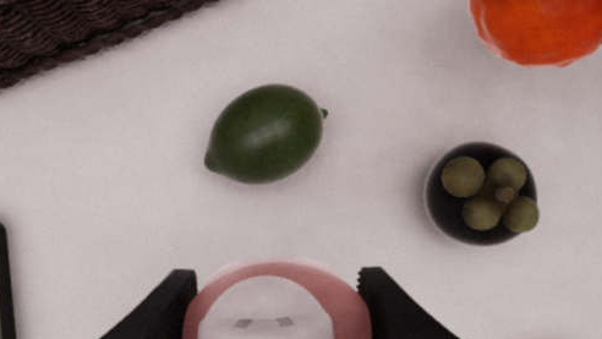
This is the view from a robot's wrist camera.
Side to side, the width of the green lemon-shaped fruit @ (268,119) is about 61 millimetres.
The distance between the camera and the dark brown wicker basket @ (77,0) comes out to 252 millimetres.
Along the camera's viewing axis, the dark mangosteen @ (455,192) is 238 millimetres out.
